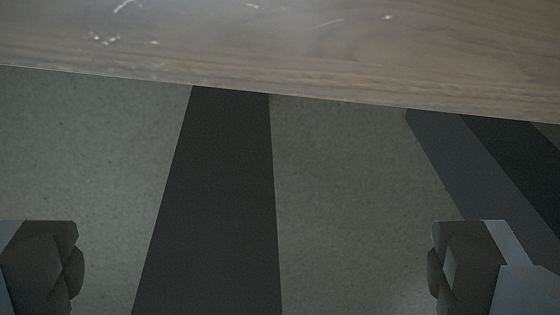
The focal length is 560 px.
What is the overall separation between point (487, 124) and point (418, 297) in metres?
0.79

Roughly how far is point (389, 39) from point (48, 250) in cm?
32.3

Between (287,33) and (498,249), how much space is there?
297 mm

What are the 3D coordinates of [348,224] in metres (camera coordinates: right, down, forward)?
(0.185, 0.182, 1.527)

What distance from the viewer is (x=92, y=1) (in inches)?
14.60

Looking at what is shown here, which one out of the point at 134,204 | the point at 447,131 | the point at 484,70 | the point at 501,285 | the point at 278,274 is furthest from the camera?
the point at 134,204

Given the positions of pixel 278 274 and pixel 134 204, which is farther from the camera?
pixel 134 204

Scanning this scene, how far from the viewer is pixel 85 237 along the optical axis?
151.0 cm

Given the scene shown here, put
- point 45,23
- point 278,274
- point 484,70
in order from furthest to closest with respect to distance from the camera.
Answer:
point 278,274 > point 484,70 > point 45,23

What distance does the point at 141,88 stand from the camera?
1321 millimetres

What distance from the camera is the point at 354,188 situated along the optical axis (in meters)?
1.47

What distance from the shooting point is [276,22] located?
1.253 feet

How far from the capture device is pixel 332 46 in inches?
15.42

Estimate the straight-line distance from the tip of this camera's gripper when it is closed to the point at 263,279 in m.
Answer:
0.46

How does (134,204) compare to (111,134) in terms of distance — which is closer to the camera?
(111,134)

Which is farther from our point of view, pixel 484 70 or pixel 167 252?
pixel 167 252

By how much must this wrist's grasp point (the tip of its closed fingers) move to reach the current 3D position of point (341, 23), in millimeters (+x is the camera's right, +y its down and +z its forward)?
(48, -110, 258)

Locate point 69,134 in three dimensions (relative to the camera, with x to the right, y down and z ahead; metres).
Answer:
(-0.512, -0.057, 1.368)

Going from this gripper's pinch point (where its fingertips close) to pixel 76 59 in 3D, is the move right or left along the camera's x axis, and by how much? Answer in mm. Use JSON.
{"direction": "left", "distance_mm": 135}

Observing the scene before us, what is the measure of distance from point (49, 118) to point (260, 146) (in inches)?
28.75

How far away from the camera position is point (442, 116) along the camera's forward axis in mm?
1140

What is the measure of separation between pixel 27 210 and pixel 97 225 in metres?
0.18

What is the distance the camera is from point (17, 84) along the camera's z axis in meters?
1.30

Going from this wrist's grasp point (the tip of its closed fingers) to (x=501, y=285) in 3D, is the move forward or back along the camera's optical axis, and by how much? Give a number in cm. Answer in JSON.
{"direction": "back", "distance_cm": 2.0}

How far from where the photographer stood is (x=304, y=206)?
4.903 feet

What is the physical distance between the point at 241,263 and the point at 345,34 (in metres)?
0.30

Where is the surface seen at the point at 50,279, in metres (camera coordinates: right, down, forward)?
(-0.044, 0.024, 0.109)
